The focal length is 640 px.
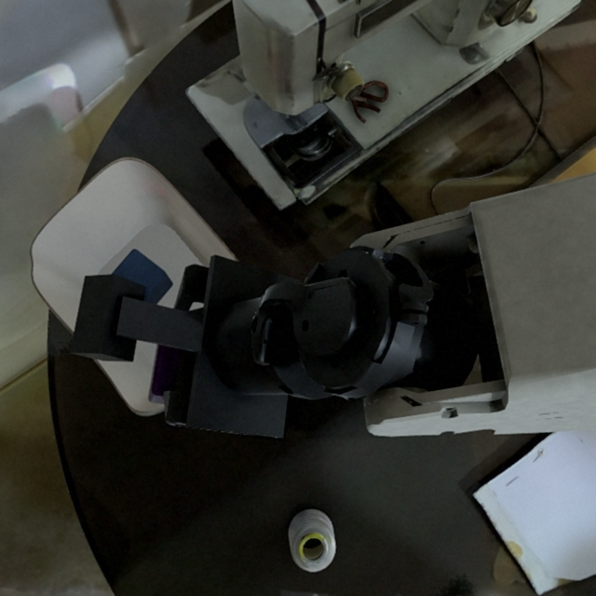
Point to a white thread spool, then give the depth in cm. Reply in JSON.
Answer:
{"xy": [314, 521], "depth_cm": 57.1}

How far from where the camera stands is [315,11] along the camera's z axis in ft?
1.56

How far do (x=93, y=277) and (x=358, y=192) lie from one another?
451mm

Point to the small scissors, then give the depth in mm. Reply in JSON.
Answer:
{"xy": [358, 101], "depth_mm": 676}

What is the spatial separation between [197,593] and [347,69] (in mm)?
523

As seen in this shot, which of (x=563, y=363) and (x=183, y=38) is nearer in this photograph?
(x=563, y=363)

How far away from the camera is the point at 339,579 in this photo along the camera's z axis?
0.65 meters

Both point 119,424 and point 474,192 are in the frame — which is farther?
point 474,192

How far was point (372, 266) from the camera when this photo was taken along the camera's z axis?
0.882ft

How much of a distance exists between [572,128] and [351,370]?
0.63 meters

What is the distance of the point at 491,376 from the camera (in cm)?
31.0

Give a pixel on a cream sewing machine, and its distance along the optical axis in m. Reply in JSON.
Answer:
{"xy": [413, 55], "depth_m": 0.693}

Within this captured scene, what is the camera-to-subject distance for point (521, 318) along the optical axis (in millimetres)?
250

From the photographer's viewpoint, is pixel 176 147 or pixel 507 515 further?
pixel 176 147

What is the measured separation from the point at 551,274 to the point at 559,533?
49.5cm

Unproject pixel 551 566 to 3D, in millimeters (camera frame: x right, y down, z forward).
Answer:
(255, 270, 643)

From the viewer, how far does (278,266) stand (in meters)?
0.72

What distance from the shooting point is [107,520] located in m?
0.65

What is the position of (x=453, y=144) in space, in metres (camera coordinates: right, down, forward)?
(0.183, -0.180, 0.753)

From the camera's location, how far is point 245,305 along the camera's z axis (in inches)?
14.33
